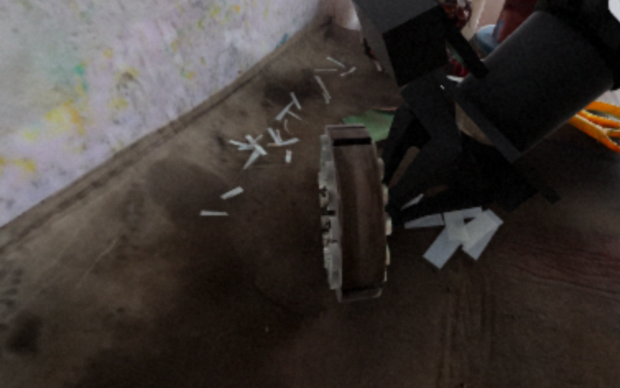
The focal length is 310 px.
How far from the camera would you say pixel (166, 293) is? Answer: 20.5 cm.
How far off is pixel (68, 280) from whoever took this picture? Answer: 20.6 cm.
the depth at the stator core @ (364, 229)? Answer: 12.7 cm.
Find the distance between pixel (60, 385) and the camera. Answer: 18.0 cm.
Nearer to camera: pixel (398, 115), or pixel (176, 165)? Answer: Pixel (398, 115).
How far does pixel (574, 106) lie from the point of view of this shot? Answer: 12.9 cm.
